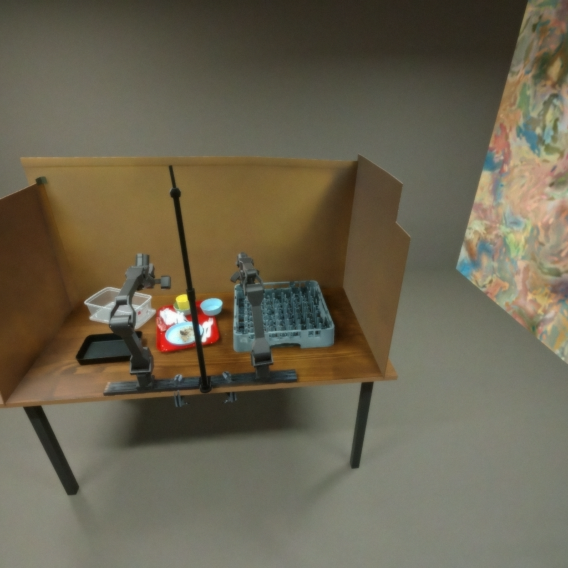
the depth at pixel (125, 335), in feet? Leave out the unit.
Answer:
4.3
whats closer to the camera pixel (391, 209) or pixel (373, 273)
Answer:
pixel (391, 209)
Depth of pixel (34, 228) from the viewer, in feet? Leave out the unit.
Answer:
5.7
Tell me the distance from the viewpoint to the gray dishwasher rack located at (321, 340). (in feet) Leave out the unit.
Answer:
5.8
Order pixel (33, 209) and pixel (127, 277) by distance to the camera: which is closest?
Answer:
pixel (127, 277)
